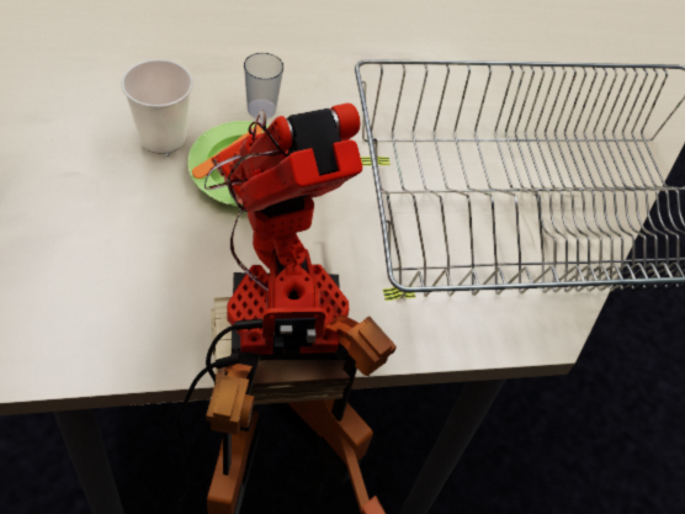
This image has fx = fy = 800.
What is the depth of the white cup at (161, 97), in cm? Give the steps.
Physical size ≈ 10.0 cm
Edge pixels: (149, 60), (178, 147)
Size in pixels = √((178 − 149)² + (147 − 60)²) = 92 px
Depth = focal length × physical size / size in pixels = 800 × 10.0 / 92 = 87.0 cm
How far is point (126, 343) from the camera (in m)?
0.75
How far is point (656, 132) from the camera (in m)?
1.01
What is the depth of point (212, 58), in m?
1.01
